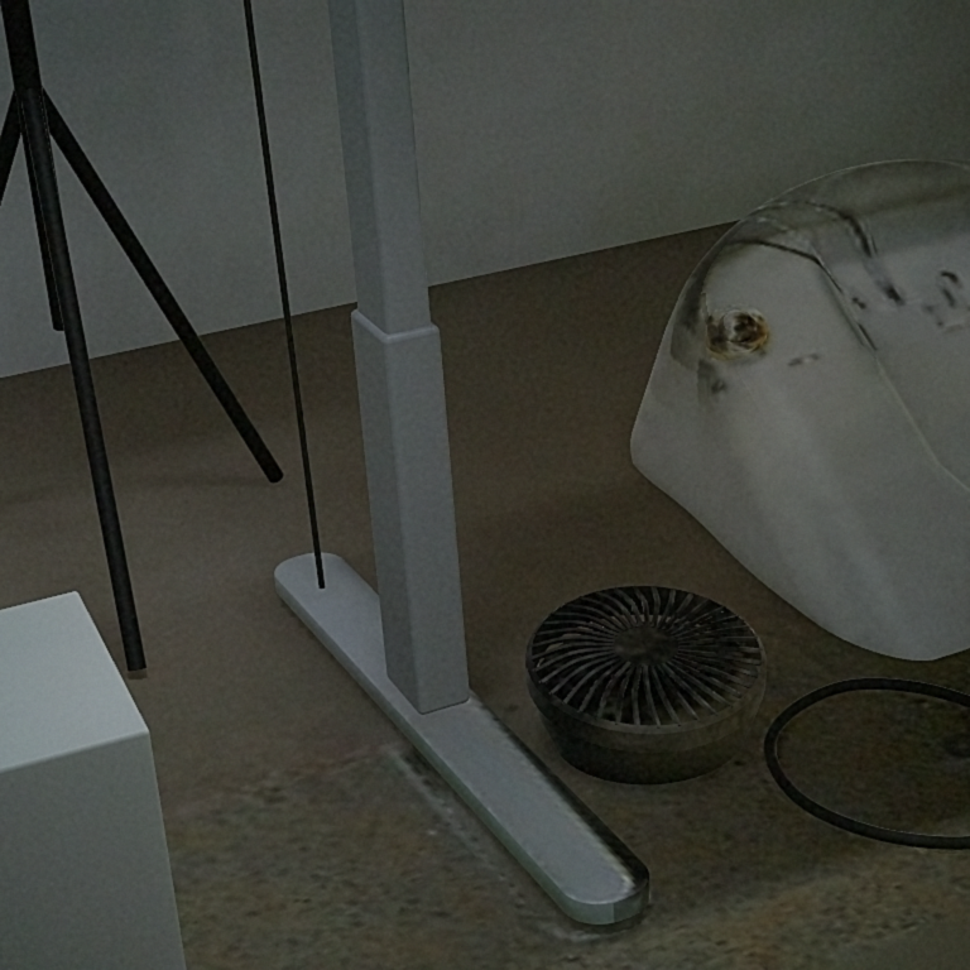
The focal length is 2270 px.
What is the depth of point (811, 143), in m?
3.17
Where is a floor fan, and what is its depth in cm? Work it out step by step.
Pixel: (663, 687)
Opposite edges: (526, 685), (765, 685)
Apparent size = 765 − 526 = 239 px
Actual size ≈ 20.2 cm
Depth = focal length × actual size / apparent size = 2270 × 20.2 / 239 = 191.9 cm
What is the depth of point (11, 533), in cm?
243.1
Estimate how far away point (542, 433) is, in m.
2.57
